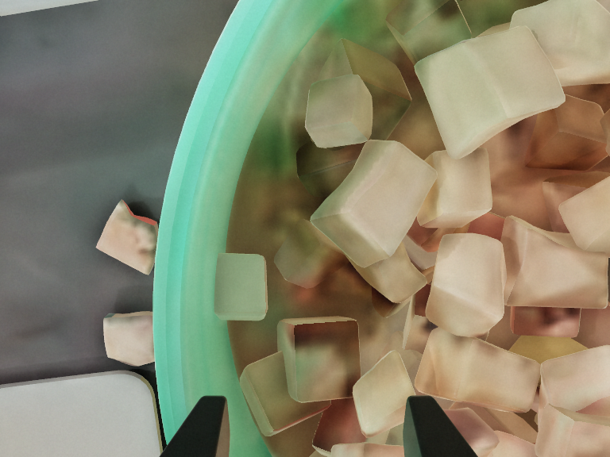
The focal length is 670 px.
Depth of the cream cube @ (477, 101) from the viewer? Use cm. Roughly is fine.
It's 16 cm away.

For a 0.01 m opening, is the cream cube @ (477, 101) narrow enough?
Nope

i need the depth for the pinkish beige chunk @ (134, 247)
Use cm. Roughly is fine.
Close to 27 cm.

